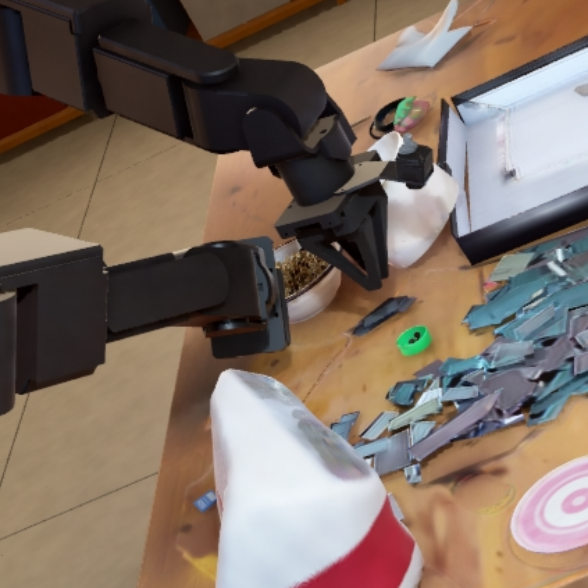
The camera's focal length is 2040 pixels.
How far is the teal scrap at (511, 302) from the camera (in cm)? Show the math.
Physical size ≈ 7.6 cm
Edge pixels: (469, 326), (546, 283)
Apparent size = sqrt((546 - 469)^2 + (326 - 283)^2) = 88 px
Distance = focal length * physical size / apparent size = 2040 * 7.6 / 88 = 176.2 cm
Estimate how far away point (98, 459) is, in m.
3.66
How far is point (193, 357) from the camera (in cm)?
196.8
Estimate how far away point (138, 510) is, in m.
3.43
